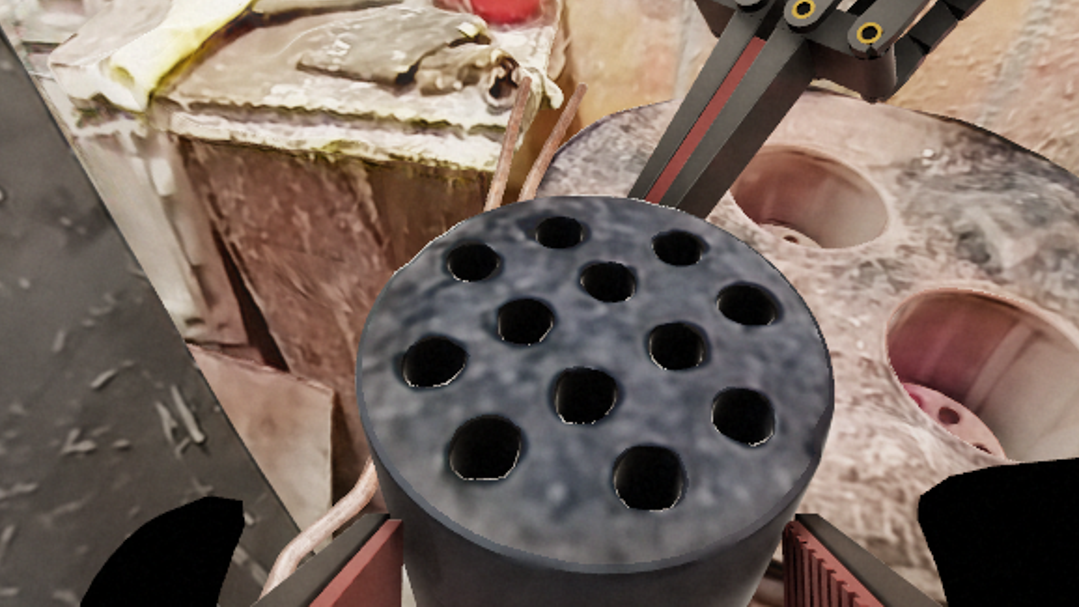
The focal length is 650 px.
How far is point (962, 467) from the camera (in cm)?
29.7
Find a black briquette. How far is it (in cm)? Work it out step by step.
Position in the image: (630, 445)
Edge pixels: (357, 400), (834, 400)
Size in pixels = 834 − 357 = 477 px
Real size ≈ 9.3 cm
Depth = focal length × real size / size in pixels = 650 × 9.3 / 477 = 12.7 cm
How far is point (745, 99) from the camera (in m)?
0.186
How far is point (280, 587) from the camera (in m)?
0.091
